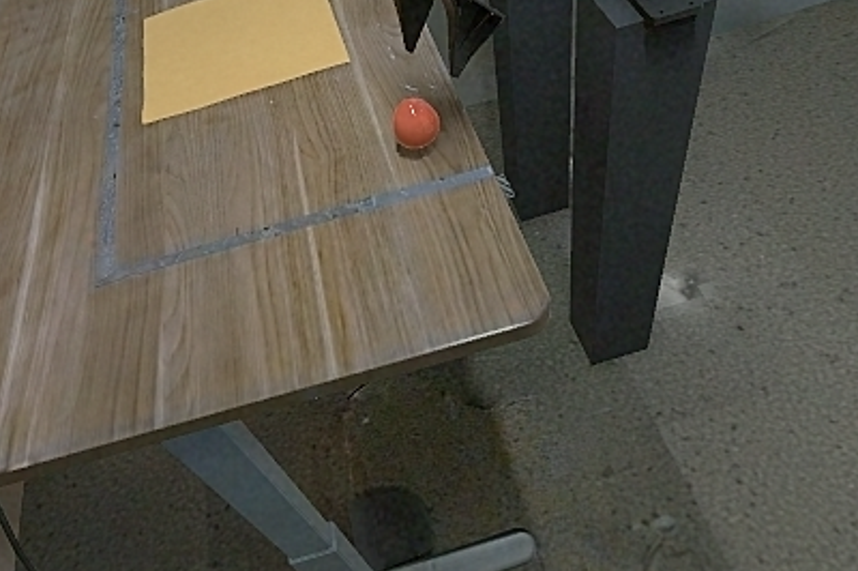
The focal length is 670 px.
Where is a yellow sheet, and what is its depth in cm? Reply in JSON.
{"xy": [217, 69], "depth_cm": 98.2}
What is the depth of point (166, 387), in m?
0.661
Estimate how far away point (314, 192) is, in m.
0.792
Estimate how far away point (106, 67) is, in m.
1.045
